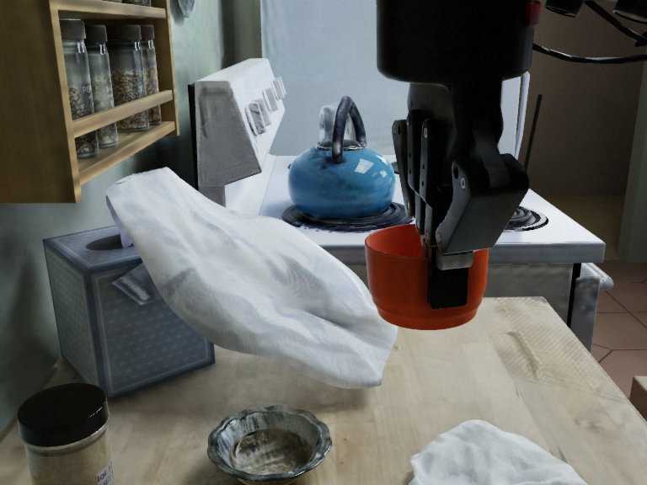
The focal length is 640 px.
<question>Is the blue kettle at (346, 171) further back in the scene than pixel (356, 41)? Answer yes or no.</question>
<answer>no</answer>
<question>Is the long white paper tissue at (254, 270) further back in the scene than the small round bowl at (291, 450)? Answer yes or no.</question>
<answer>yes</answer>
<question>Is pixel (8, 481) further back in the scene than pixel (334, 163)? Answer yes or no.</question>
<answer>no</answer>
<question>Is pixel (321, 8) further back in the scene than pixel (127, 417)? Answer yes or no.</question>
<answer>yes</answer>
<question>Is pixel (330, 228) further back in the scene than pixel (350, 336)? Answer yes or no.</question>
<answer>yes</answer>
<question>Distance of the blue kettle at (346, 171) relative to the small round bowl at (291, 450), in millimeters?</question>
<answer>approximately 628 millimetres</answer>
